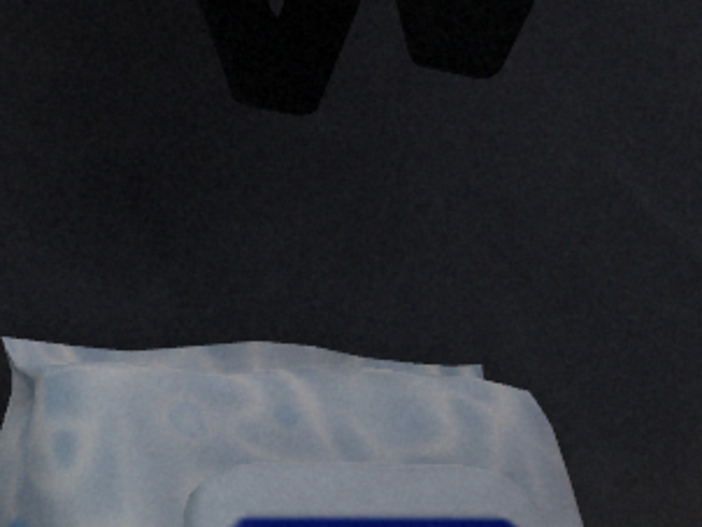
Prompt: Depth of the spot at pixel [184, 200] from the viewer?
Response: Approximately 38.9 centimeters.

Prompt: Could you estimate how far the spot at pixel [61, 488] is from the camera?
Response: It's about 29.8 centimeters away.

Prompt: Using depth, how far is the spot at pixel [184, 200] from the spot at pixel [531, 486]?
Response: Straight line: 9.1 centimeters.

